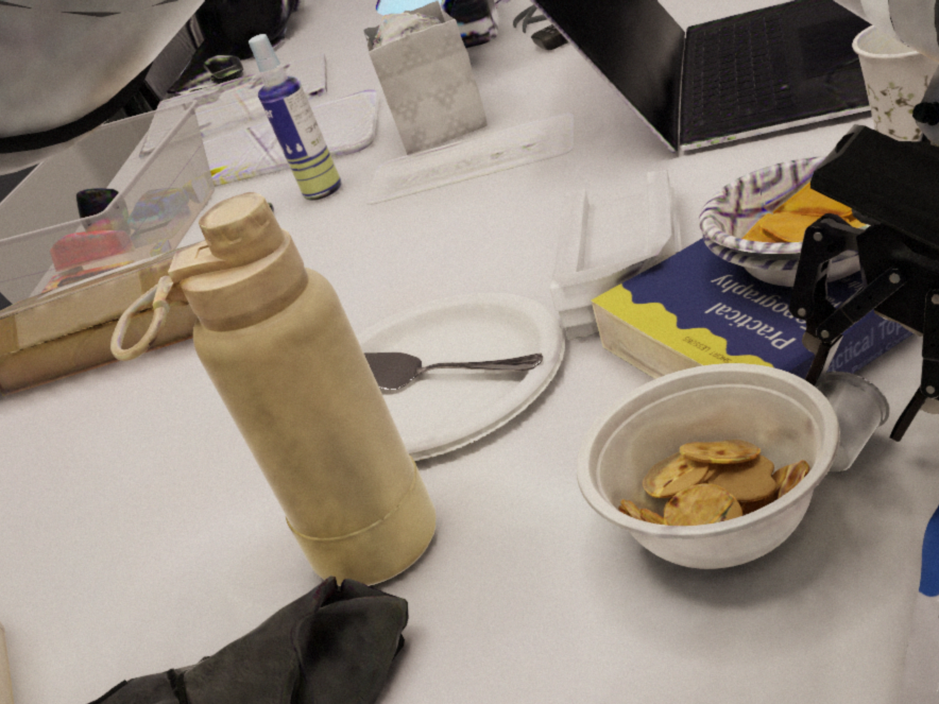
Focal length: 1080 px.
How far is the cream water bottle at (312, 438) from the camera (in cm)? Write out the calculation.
Actual span ≈ 8.8 cm
Endpoints: (258, 464), (386, 404)
Span in pixels = √((386 − 258)² + (464 − 404)²) = 141 px
Distance from the camera = focal length × actual span ÷ span in pixels = 1080 × 8.8 ÷ 141 = 67.4 cm
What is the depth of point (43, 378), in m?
1.119
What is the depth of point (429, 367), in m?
0.896
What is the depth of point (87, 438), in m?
1.003
